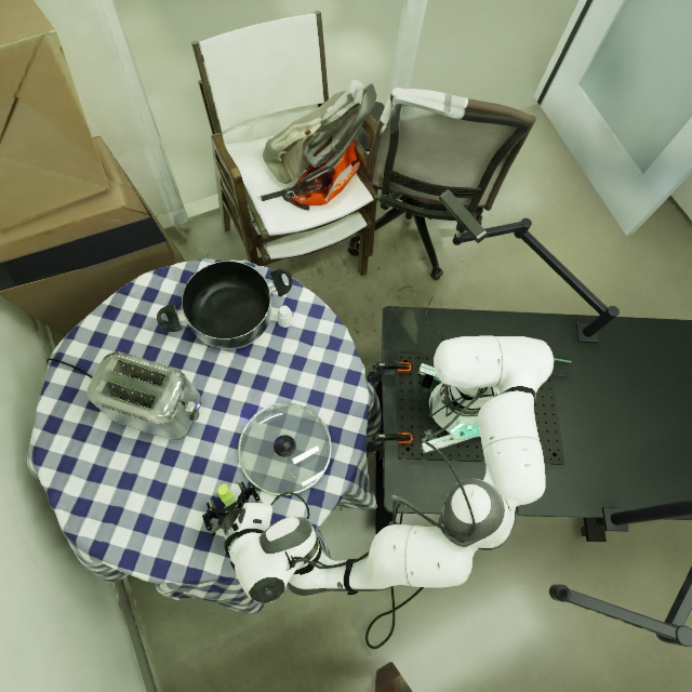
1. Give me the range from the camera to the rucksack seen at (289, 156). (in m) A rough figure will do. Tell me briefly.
1.9 m from the camera.
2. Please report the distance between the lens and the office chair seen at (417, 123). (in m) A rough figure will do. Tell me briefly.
The depth is 1.6 m.
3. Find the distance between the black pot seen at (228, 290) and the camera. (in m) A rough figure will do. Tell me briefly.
Its depth is about 1.6 m.
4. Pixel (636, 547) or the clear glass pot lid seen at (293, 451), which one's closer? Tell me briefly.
The clear glass pot lid seen at (293, 451), I think.
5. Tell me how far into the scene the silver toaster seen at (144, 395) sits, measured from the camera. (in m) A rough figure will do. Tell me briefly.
Approximately 1.3 m.
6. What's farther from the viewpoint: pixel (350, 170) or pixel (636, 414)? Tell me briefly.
Pixel (350, 170) is further.
